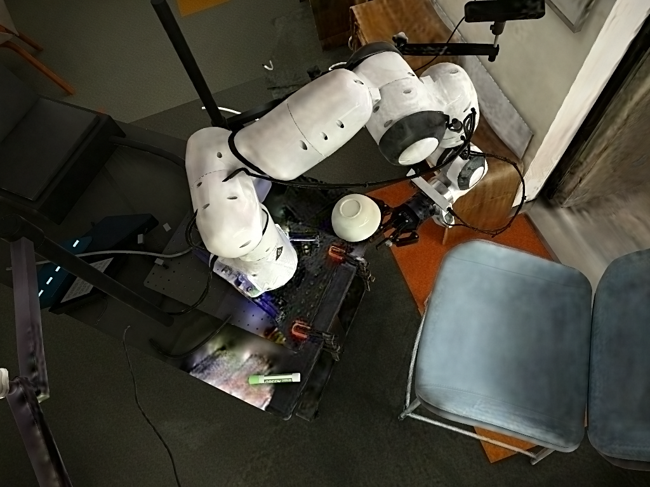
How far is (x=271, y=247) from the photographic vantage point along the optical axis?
2.908 ft

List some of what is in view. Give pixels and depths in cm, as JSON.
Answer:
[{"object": "white bowl", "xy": [357, 224], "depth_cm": 103.9}, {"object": "green marker", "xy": [268, 379], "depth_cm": 95.0}, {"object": "blue grey chair", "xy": [525, 307], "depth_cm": 112.6}]

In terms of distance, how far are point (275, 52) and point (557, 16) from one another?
1.779m

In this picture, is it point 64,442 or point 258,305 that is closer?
point 258,305

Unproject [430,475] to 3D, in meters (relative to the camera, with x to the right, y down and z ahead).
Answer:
(0.377, 0.834, 1.507)

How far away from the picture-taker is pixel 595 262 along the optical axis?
69.69 inches

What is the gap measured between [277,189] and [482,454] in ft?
3.932

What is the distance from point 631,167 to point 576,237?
0.344 meters

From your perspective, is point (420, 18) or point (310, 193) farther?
point (420, 18)

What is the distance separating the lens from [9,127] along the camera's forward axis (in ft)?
4.133

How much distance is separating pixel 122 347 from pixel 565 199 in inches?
79.70

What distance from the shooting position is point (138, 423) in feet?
5.611

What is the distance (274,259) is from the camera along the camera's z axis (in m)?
0.922

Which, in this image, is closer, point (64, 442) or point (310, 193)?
point (310, 193)

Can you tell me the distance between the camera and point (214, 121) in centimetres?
106.4

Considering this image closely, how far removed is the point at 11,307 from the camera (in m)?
2.019

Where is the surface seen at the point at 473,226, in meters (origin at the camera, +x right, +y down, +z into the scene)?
(0.642, -0.076, 1.820)

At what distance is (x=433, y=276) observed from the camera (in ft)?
6.006
